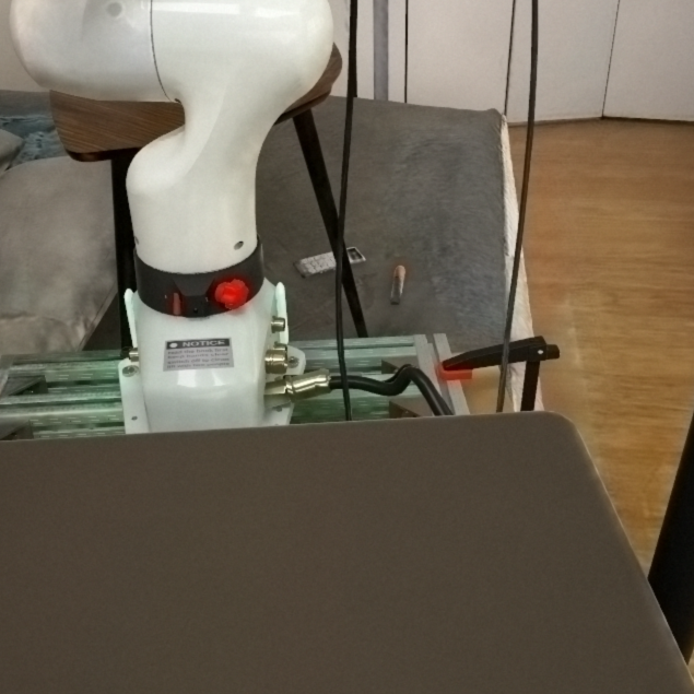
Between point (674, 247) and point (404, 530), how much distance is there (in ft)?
7.936

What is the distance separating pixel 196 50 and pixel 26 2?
0.443 ft

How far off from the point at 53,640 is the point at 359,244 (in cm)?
139.3

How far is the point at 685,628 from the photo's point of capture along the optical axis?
0.531 metres

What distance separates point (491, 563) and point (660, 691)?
107 millimetres

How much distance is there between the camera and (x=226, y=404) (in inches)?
31.33

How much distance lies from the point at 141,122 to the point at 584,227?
78.42 inches

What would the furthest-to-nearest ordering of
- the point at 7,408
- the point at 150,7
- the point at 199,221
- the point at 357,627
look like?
1. the point at 7,408
2. the point at 199,221
3. the point at 150,7
4. the point at 357,627

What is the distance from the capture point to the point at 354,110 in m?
2.416

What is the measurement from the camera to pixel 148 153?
0.780 metres

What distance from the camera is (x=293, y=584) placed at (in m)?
0.485

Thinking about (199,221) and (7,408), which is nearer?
(199,221)

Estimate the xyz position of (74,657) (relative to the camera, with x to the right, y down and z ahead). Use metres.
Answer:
(-0.134, 0.153, 0.448)

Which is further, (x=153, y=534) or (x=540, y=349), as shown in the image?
(x=540, y=349)

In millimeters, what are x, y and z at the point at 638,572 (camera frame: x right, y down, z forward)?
(160, 123, 497)

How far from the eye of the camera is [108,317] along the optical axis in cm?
160.5

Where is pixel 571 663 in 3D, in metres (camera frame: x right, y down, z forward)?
(0.109, 0.154, 0.441)

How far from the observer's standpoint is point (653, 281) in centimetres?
256.1

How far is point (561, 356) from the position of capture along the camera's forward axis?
2285 mm

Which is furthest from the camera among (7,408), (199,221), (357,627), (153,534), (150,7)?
(7,408)

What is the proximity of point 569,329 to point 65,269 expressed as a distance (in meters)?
1.397

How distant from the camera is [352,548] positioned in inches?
19.95

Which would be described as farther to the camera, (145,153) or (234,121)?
(145,153)
